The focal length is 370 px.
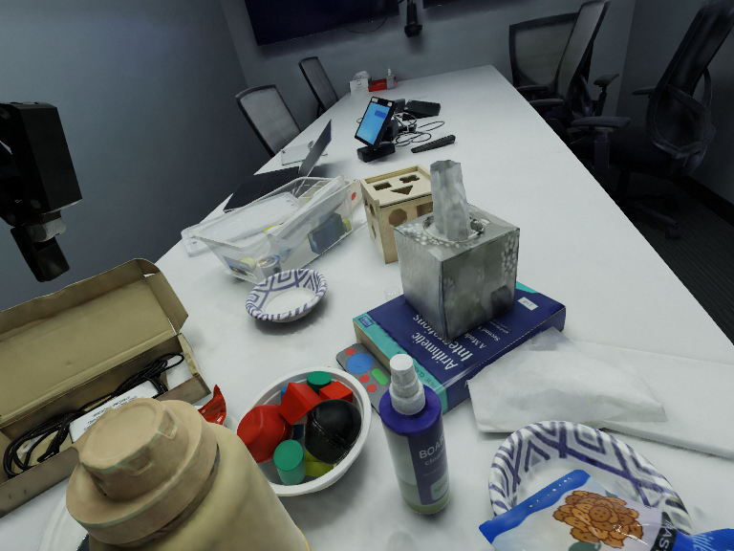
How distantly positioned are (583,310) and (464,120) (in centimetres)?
134.9

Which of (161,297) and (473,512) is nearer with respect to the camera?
(473,512)

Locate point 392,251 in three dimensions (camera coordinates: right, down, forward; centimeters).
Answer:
(5.1, -4.9, 74.1)

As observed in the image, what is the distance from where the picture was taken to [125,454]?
166mm

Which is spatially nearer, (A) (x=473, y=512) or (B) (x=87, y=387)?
(A) (x=473, y=512)

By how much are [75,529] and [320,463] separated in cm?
28.8

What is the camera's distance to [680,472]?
0.349 meters

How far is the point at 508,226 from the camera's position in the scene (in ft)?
1.468

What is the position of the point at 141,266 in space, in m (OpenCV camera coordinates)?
(-0.379, -0.015, 0.617)

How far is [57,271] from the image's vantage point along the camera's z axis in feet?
0.791

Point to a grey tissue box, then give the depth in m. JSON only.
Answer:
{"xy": [455, 305], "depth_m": 0.454}

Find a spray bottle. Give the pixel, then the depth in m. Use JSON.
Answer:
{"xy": [428, 454], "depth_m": 0.302}

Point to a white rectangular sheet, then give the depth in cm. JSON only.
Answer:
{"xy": [705, 389], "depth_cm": 39.8}

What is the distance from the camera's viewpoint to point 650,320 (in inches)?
20.00

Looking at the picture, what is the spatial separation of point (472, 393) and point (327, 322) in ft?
0.938

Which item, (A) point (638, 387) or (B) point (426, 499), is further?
(A) point (638, 387)

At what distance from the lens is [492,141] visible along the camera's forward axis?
1.322 meters

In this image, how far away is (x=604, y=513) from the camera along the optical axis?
0.920ft

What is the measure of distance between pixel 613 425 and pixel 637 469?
65 millimetres

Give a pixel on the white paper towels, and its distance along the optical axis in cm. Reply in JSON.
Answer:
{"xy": [539, 385], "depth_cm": 41.6}

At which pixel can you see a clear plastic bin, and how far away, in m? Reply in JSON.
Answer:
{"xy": [246, 249], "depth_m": 0.659}

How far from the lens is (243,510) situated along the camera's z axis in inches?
8.34
